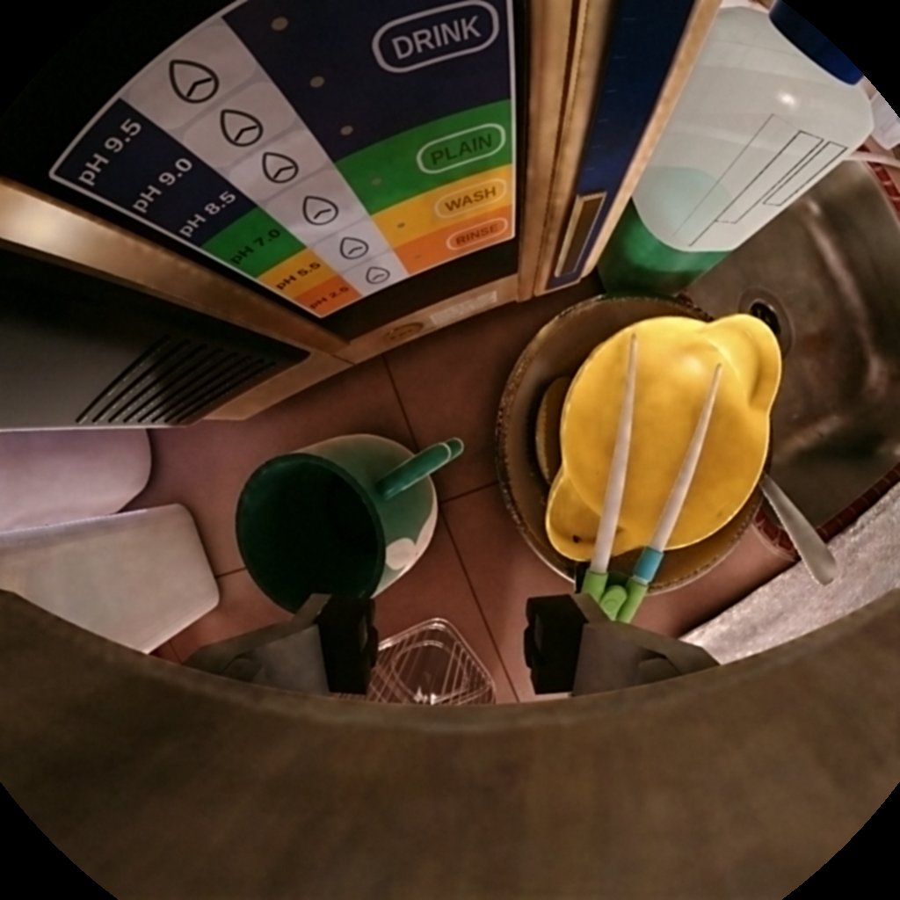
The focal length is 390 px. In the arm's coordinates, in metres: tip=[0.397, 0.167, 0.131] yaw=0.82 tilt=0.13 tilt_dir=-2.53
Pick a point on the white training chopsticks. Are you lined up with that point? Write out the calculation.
White training chopsticks: pixel (603, 584)
Where the gripper would land: (481, 511)
Gap right in the picture ≈ 0.060 m
Gap up in the picture ≈ -0.023 m
Picture right, in the arm's axes = (cos(yaw), sin(yaw)) = (cos(0.82), sin(0.82)) = (0.682, 0.731)
Picture up, in the arm's axes = (-sin(yaw), cos(yaw)) = (-0.731, 0.682)
Move = gap right × picture right + gap up × picture up = 0.060 × (0.682, 0.731) + (-0.023) × (-0.731, 0.682) = (0.058, 0.028) m
Goal = tip + move = (0.397, 0.167) + (0.058, 0.028) = (0.455, 0.195) m
Length of the move = √(0.058² + 0.028²) = 0.064 m
Lined up (within 0.02 m)? 0.064 ≥ 0.02, so no
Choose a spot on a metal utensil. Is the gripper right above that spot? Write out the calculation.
Metal utensil: pixel (828, 573)
Where the gripper would land: (481, 511)
Gap right in the picture ≈ 0.212 m
Gap up in the picture ≈ -0.034 m
Picture right, in the arm's axes = (cos(yaw), sin(yaw)) = (cos(0.82), sin(0.82)) = (0.682, 0.731)
Picture up, in the arm's axes = (-sin(yaw), cos(yaw)) = (-0.731, 0.682)
Move = gap right × picture right + gap up × picture up = 0.212 × (0.682, 0.731) + (-0.034) × (-0.731, 0.682) = (0.169, 0.132) m
Goal = tip + move = (0.397, 0.167) + (0.169, 0.132) = (0.566, 0.299) m
Length of the move = √(0.169² + 0.132²) = 0.214 m
Lined up (within 0.02 m)? 0.214 ≥ 0.02, so no
